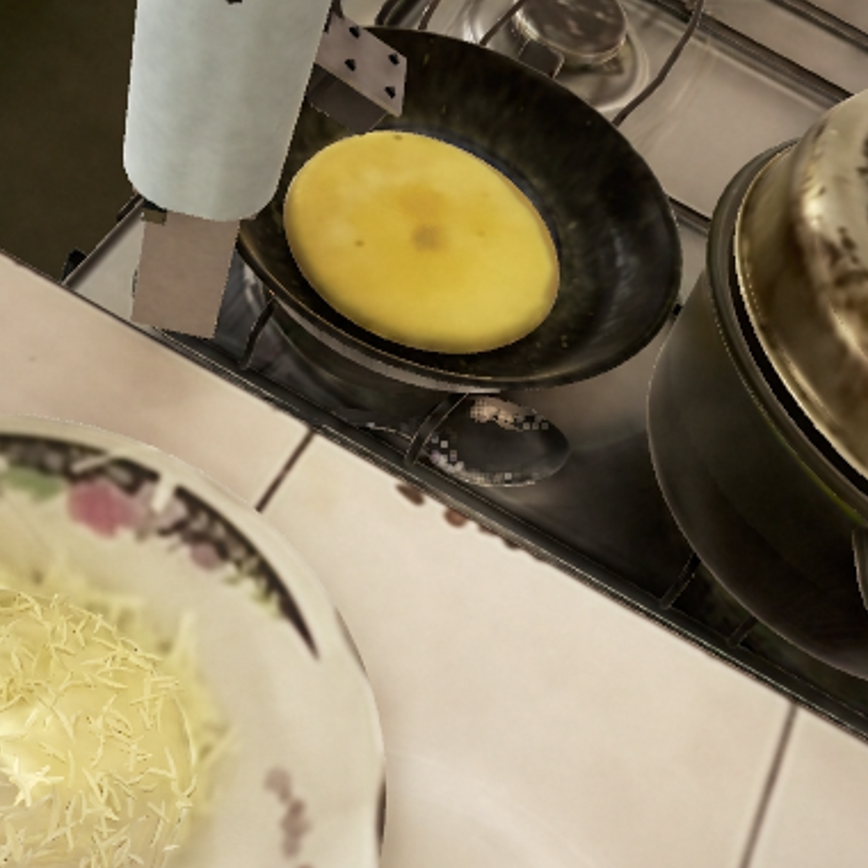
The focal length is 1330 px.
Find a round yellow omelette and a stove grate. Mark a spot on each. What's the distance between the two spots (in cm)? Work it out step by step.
Round yellow omelette: at (446, 243), depth: about 63.5 cm
Stove grate: at (588, 567), depth: about 60.3 cm
Offset across the image: about 16.4 cm
Depth offset = 63.5 - 60.3 = 3.2 cm
Distance = sqrt(offset across the image^2 + depth offset^2) = sqrt(16.4^2 + 3.2^2) = 16.7 cm
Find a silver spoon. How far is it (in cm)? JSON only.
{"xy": [471, 428], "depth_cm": 64.3}
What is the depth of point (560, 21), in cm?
79.9
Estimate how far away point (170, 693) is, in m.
0.412
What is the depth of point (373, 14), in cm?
80.2
